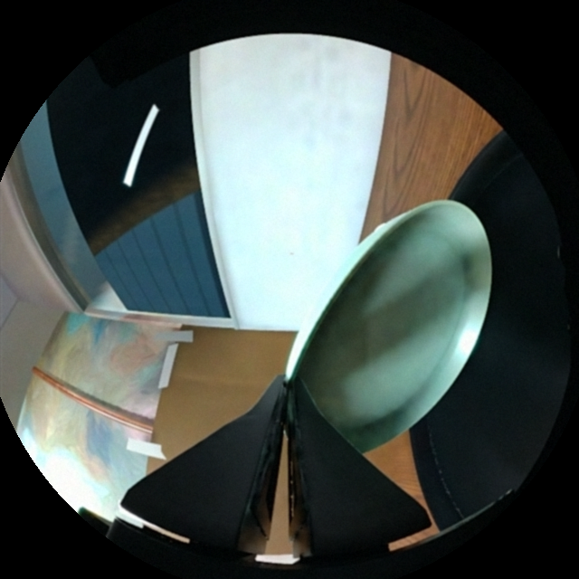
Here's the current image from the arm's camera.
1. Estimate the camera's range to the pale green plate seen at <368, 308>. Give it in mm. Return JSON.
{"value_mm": 98}
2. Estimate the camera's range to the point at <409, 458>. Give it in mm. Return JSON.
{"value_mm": 201}
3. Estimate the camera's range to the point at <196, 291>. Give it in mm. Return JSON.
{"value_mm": 693}
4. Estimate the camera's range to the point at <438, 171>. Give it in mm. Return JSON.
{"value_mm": 186}
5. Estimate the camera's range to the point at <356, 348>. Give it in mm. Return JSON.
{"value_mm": 104}
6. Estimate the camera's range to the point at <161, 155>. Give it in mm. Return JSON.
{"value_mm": 364}
